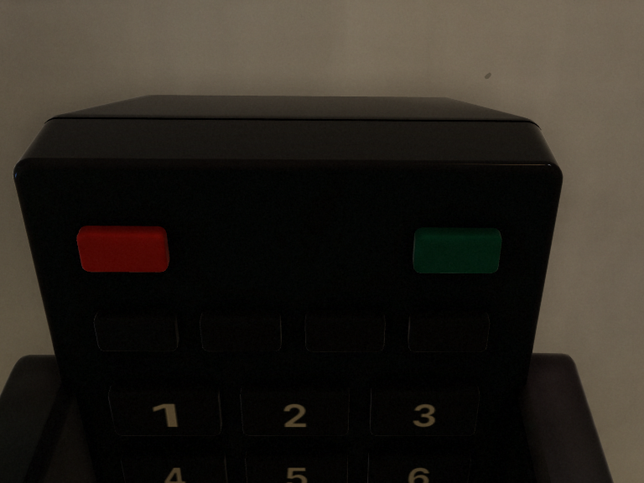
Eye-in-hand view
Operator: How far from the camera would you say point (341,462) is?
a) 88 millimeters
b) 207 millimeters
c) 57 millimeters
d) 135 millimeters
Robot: a
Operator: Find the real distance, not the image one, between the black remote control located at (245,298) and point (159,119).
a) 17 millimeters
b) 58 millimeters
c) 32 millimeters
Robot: a
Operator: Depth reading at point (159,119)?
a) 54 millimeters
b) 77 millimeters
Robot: b
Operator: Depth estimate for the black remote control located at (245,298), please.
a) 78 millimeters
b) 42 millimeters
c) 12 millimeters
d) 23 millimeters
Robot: a
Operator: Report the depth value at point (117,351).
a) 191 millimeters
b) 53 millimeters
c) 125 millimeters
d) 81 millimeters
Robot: d
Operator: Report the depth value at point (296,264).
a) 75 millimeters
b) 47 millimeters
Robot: a
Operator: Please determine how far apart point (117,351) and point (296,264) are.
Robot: 20 millimeters
